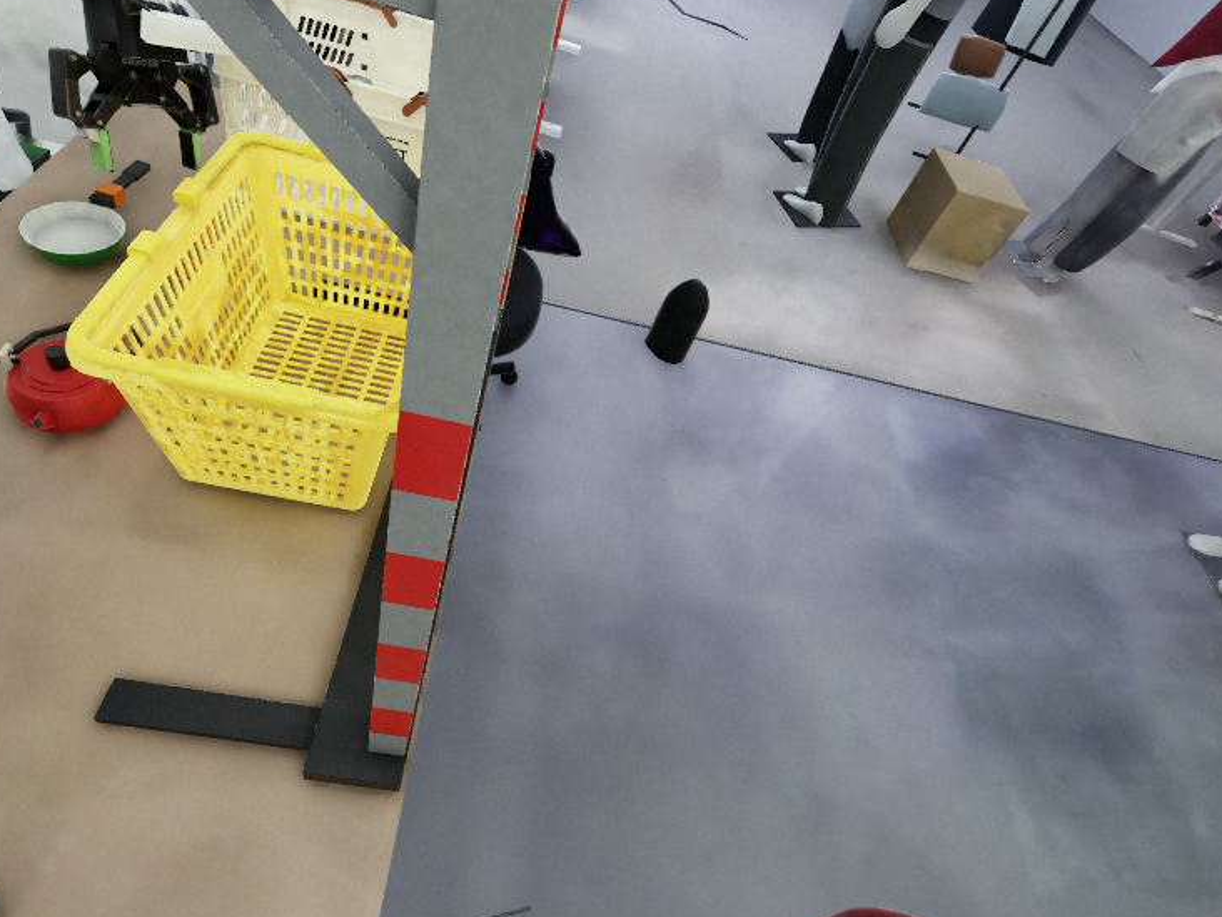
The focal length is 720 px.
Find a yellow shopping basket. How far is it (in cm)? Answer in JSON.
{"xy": [241, 156], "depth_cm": 72.9}
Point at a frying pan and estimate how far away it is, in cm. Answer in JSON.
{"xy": [49, 227], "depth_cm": 84.0}
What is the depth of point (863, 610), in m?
1.937
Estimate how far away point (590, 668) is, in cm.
162.3
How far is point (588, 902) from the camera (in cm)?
132.7
